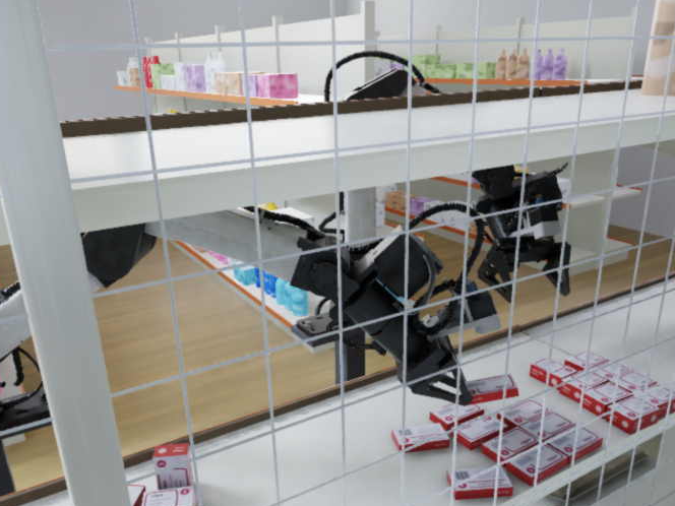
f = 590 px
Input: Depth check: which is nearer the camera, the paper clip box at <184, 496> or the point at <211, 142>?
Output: point at <211, 142>
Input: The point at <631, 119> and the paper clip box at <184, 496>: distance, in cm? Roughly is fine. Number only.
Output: 61
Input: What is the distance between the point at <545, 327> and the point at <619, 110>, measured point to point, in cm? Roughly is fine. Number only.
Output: 48
